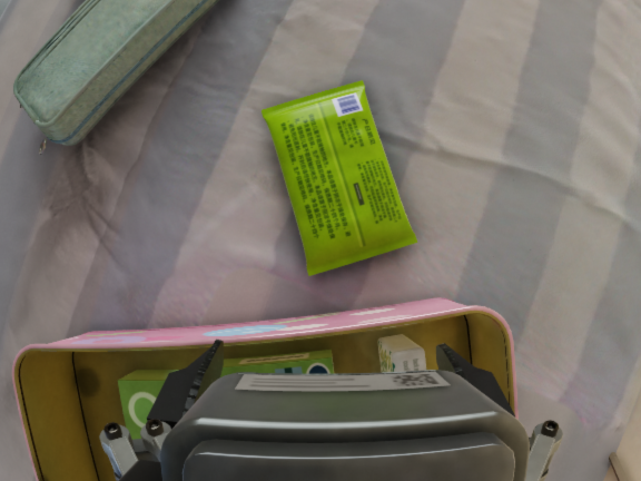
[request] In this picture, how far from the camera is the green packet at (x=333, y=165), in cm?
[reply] 26.1 cm
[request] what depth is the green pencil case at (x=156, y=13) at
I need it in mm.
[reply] 248 mm
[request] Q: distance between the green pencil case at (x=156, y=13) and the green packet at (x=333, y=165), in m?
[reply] 0.154 m
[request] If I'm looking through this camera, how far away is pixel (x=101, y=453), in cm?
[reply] 27.2 cm
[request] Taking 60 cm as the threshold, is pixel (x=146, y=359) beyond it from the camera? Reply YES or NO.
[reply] NO
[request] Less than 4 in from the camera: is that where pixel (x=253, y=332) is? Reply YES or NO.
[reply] NO
